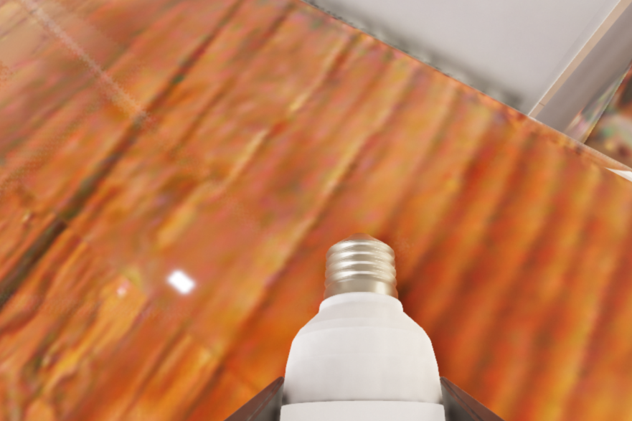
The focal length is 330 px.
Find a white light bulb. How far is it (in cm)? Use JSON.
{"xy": [343, 419], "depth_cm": 7.8}
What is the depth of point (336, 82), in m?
0.18
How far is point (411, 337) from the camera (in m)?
0.09
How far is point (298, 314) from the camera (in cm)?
14.0
